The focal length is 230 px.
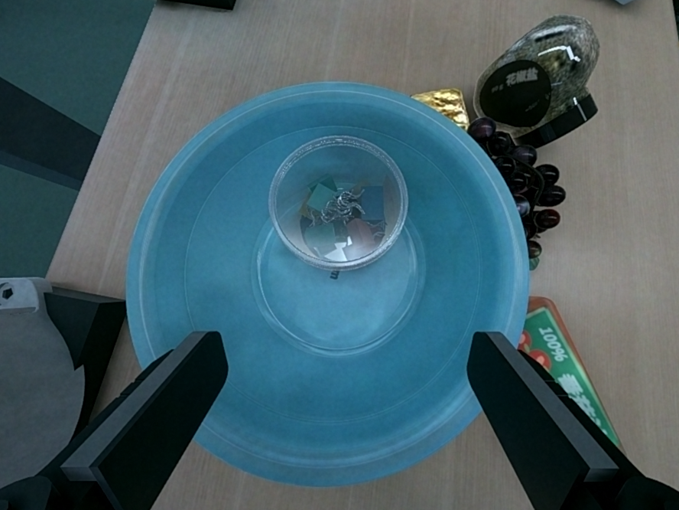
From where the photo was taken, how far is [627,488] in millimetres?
35

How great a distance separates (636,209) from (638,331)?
11.5 cm

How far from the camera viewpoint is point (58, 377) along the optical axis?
18.3 centimetres

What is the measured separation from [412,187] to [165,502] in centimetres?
31.4

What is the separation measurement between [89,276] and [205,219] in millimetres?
153

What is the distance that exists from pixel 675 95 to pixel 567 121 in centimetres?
20.1

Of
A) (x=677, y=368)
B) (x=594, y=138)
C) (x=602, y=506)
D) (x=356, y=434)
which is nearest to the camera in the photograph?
(x=602, y=506)

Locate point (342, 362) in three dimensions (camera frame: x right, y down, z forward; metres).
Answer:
(0.005, 0.084, 0.187)

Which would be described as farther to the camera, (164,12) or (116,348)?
(164,12)

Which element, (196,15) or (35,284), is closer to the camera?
(35,284)

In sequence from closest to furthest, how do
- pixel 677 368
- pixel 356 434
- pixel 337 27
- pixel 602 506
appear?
pixel 602 506, pixel 356 434, pixel 677 368, pixel 337 27

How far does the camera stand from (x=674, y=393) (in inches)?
6.91

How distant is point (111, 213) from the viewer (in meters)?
0.236

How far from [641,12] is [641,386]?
1.338ft

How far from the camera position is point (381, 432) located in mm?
124

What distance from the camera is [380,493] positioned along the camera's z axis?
187mm

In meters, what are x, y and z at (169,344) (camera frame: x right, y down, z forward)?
(-0.091, 0.048, 0.135)

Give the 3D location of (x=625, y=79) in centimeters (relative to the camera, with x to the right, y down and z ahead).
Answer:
(31.5, -19.3, 21.2)

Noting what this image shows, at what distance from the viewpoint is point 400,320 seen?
19.7cm

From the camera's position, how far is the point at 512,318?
0.379ft

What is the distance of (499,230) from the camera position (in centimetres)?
12.6

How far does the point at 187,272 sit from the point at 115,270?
0.410 feet

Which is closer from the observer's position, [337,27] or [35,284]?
[35,284]
